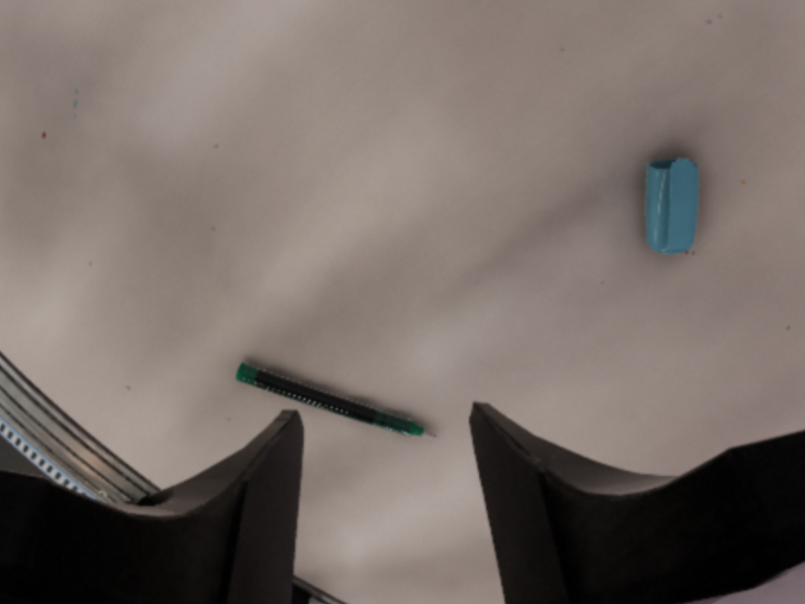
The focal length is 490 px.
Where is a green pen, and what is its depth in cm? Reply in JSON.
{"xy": [262, 382], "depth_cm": 27.1}
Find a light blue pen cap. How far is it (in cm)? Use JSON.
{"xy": [662, 226], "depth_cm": 19.1}
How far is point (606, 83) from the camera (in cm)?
17.3
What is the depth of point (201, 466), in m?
0.342
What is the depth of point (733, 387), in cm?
25.1
